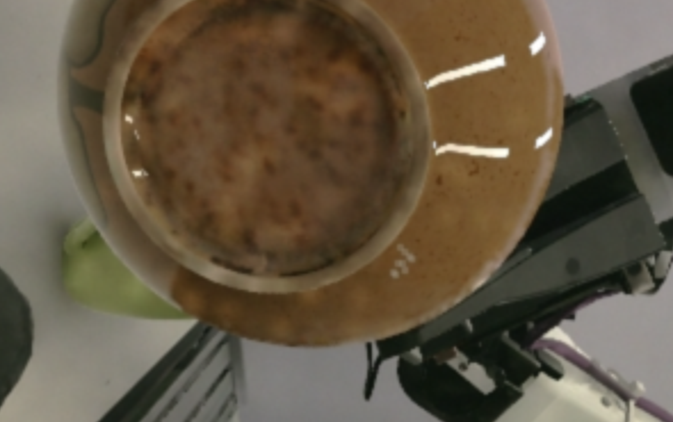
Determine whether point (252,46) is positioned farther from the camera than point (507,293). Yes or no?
no

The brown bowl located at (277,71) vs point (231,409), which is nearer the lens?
Out of the brown bowl located at (277,71) and point (231,409), closest to the camera is the brown bowl located at (277,71).

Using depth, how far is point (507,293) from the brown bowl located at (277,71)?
Going straight from point (507,293) to the brown bowl located at (277,71) covers 0.112 meters.

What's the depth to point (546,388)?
Point (546,388) is at a depth of 0.388 meters.

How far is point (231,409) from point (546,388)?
The vector from point (231,409) to point (546,388) has a length of 0.488 meters.

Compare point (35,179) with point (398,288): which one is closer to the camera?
Comparing point (35,179) with point (398,288), the nearer to the camera is point (398,288).

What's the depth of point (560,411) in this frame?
Seen from the camera, point (560,411) lies at a depth of 0.397 meters.

